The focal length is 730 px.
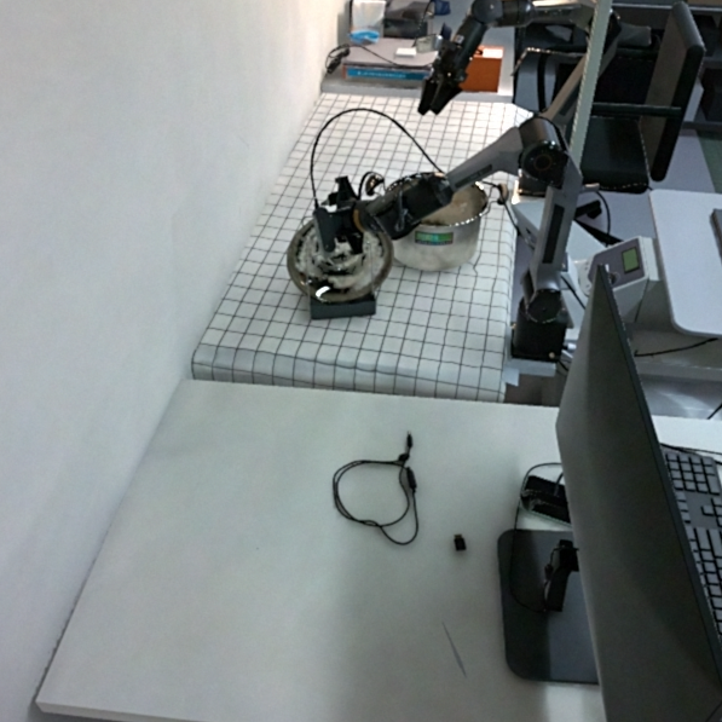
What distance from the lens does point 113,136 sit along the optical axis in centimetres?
101.9

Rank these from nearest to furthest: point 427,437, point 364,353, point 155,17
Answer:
point 155,17 < point 427,437 < point 364,353

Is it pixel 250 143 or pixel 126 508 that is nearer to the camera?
pixel 126 508

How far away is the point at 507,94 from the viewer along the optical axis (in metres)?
2.269

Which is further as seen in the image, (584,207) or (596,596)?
(584,207)

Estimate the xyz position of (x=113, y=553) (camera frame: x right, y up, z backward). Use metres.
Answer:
(-0.374, -0.290, -1.097)

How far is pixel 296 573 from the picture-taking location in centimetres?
107.0

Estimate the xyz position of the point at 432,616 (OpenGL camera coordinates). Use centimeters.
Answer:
(10.0, -35.8, -102.0)

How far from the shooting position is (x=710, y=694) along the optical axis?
564 mm

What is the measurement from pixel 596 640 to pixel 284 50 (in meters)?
1.587

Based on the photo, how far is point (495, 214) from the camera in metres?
1.772

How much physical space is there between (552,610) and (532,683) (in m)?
0.104

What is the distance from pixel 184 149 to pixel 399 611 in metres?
0.846

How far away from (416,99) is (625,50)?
37.56 inches

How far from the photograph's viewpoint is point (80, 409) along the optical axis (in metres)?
1.005

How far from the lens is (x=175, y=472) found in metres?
1.208

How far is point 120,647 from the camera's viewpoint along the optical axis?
0.990 m
